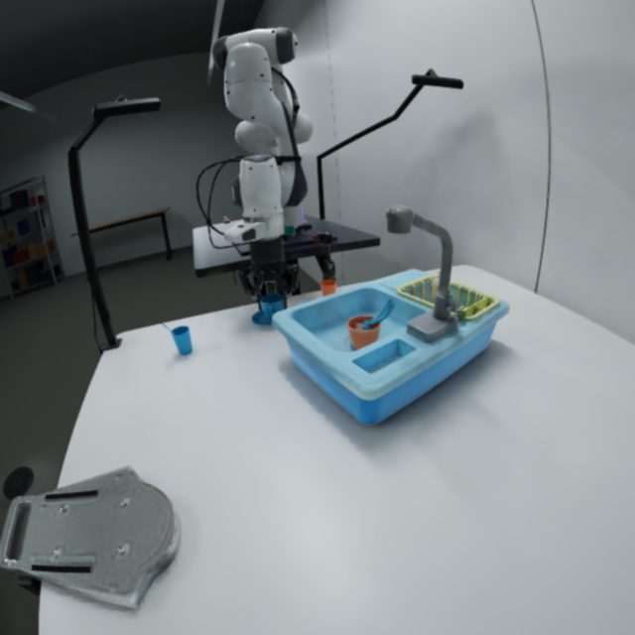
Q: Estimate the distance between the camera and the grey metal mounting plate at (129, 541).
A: Somewhere near 24.0 cm.
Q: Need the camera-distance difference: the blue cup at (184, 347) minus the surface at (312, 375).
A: 9.6 cm behind.
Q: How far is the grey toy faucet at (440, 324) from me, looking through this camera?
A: Looks like 44.8 cm.
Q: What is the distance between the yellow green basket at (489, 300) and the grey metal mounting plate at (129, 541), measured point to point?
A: I get 68.7 cm.
